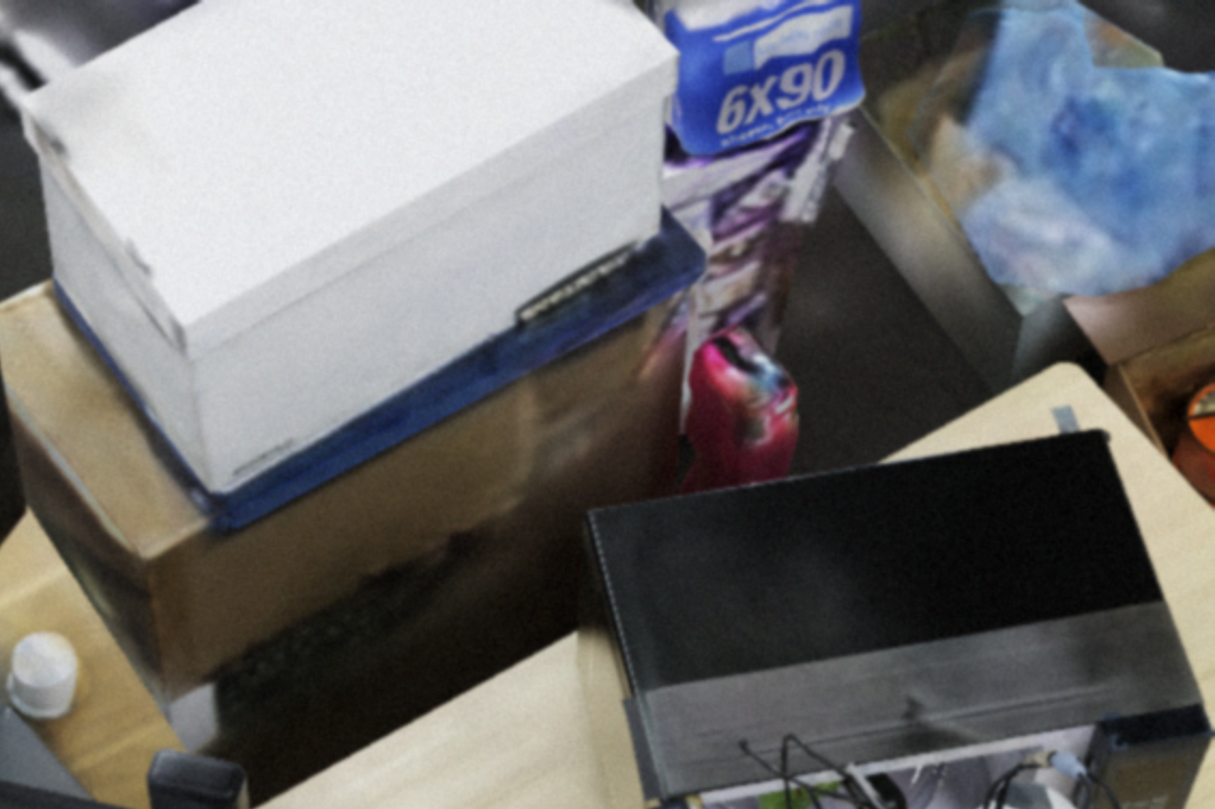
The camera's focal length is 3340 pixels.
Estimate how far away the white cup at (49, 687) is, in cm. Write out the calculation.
Physical span: about 7.4 cm
Edge pixels: (24, 637), (64, 716)
Span in pixels = sqrt((64 - 24)^2 + (716 - 637)^2) = 89 px
Depth = focal length * physical span / span in pixels = 3340 * 7.4 / 89 = 277.7 cm
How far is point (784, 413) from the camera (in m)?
3.128
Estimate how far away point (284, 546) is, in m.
3.045
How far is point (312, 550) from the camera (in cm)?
307.8
